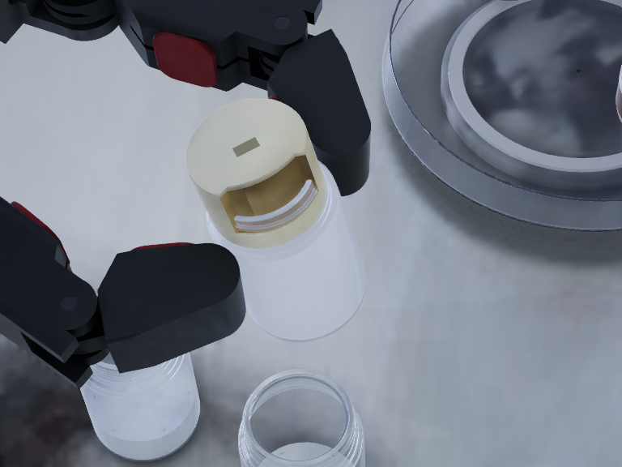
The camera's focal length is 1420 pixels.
Q: I'd like to know which is nearer the camera: the white salt jar at <325, 282> or the spot at pixel <563, 415>. Answer in a sentence.
A: That would be the white salt jar at <325, 282>.
Q: I'd like to know which is nearer the camera: the beige cap at <232, 146> or the clear jar at <283, 405>. Answer in a sentence.
A: That would be the beige cap.
Q: I'd like to know which is nearer the camera: the spot at pixel <243, 370> or the spot at pixel <304, 75>. Answer in a sentence.
A: That would be the spot at pixel <304, 75>.
Q: I'd like to know which is nearer the camera: the spot at pixel <270, 12> or the spot at pixel <82, 458>. Answer in a sentence.
A: That would be the spot at pixel <270, 12>.
Q: Find the depth of the spot at pixel <66, 10>. Report lengths in inches. Tell me briefly.
A: About 23.7 inches from the camera.
Q: If I drew a straight line from the clear jar at <283, 405> to the white salt jar at <325, 282>, how long would it be? Report lengths in inches. Tell me briefly.
A: Around 3.8 inches.
Q: Please compute the straight-line distance between the beige cap at <232, 146> and the spot at pixel <590, 247>. Report lengths in inches. Answer in a sentence.
A: It comes to 11.2 inches.
